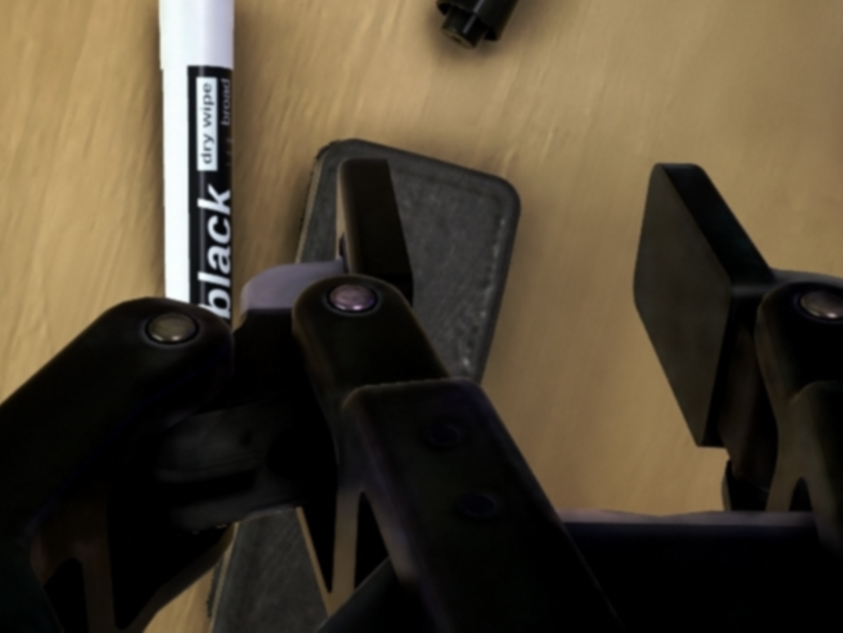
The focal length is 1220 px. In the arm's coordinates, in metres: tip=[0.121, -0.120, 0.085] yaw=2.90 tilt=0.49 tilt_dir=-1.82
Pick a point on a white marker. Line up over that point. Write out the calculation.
White marker: pixel (201, 240)
Spot straight below the gripper: (429, 238)
Offset right in the picture ~ -0.053 m
Offset up in the picture ~ -0.002 m
Picture right, in the arm's axes = (cos(yaw), sin(yaw)) = (cos(2.90), sin(2.90)) = (-0.971, 0.239)
Picture up, in the arm's axes = (-sin(yaw), cos(yaw)) = (-0.239, -0.971)
Move = offset right * picture right + offset up * picture up = -0.053 * (-0.971, 0.239) + (-0.002) * (-0.239, -0.971) = (0.052, -0.011) m
Goal = tip + move = (0.121, -0.120) + (0.052, -0.011) = (0.173, -0.131) m
Distance to move = sqrt(0.052**2 + (-0.011)**2) = 0.053 m
Lined up before moving (within 0.02 m)? 0.053 >= 0.02, so no
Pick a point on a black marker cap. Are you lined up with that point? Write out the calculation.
Black marker cap: pixel (465, 0)
Spot straight below the gripper: (429, 238)
Offset right in the picture ~ 0.009 m
Offset up in the picture ~ 0.057 m
Picture right, in the arm's axes = (cos(yaw), sin(yaw)) = (cos(2.90), sin(2.90)) = (-0.971, 0.239)
Picture up, in the arm's axes = (-sin(yaw), cos(yaw)) = (-0.239, -0.971)
Move = offset right * picture right + offset up * picture up = 0.009 * (-0.971, 0.239) + 0.057 * (-0.239, -0.971) = (-0.022, -0.053) m
Goal = tip + move = (0.121, -0.120) + (-0.022, -0.053) = (0.099, -0.173) m
Distance to move = sqrt((-0.022)**2 + (-0.053)**2) = 0.057 m
Lined up (within 0.02 m)? 0.057 >= 0.02, so no
